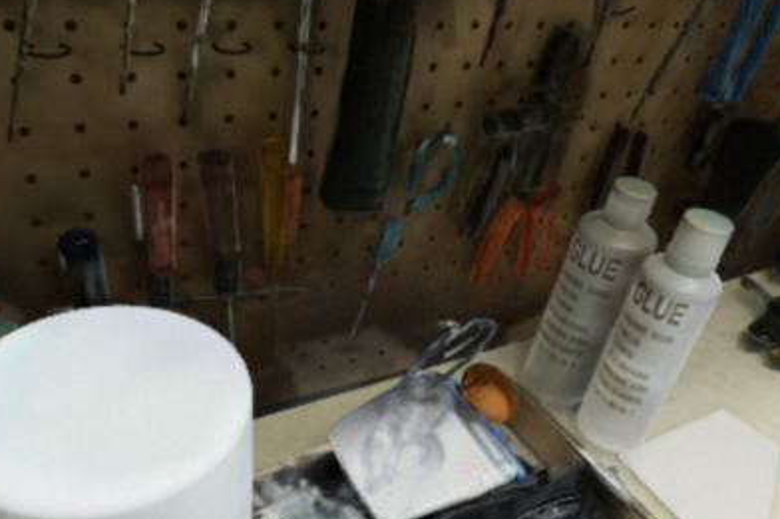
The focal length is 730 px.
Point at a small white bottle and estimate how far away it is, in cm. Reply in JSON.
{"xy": [667, 325], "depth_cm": 45.1}
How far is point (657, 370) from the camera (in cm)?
47.1
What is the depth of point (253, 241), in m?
0.45
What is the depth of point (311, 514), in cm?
41.8
